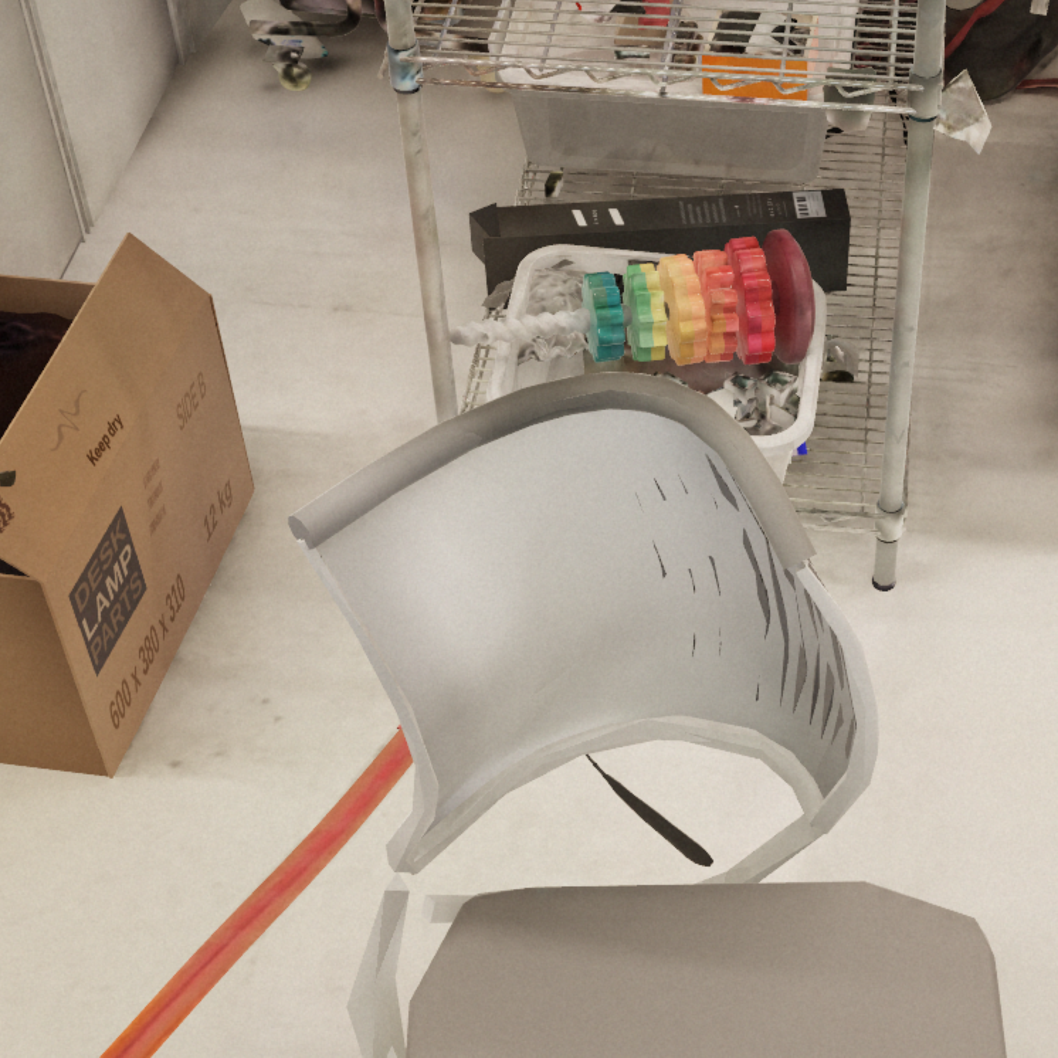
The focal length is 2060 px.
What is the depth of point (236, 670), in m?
2.331
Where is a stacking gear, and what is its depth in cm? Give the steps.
Pixel: (688, 329)
Endpoints: (676, 255), (691, 362)
Apparent span = √((691 − 676)² + (362 − 255)²) = 108 px
Physical span ≈ 12.2 cm
Distance from the camera = focal length × physical span ÷ apparent span = 2060 × 12.2 ÷ 108 = 232.7 cm
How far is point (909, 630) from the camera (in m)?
2.360
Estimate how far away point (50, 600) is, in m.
2.022
